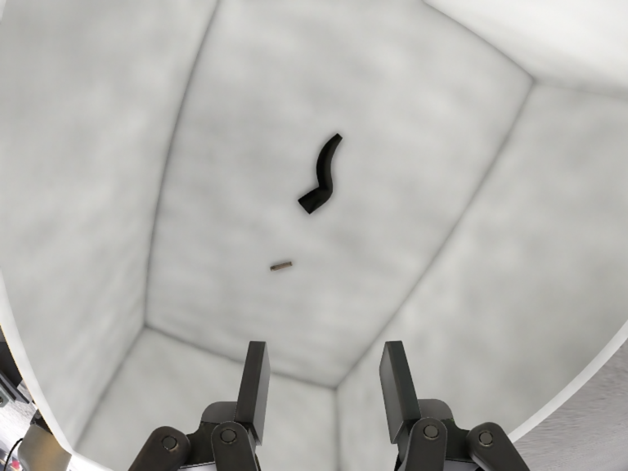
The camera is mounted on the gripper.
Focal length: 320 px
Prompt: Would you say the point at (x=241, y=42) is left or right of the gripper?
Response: Left

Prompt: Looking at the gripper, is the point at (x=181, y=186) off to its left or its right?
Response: Left

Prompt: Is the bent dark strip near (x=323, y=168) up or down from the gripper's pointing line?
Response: Down

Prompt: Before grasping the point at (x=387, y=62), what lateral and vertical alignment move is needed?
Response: Right by 8.2 centimeters / up by 11.8 centimeters

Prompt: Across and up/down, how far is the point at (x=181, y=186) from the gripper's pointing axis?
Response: Left by 18.8 centimeters / down by 4.1 centimeters

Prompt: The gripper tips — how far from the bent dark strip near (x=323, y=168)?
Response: 29.4 centimeters

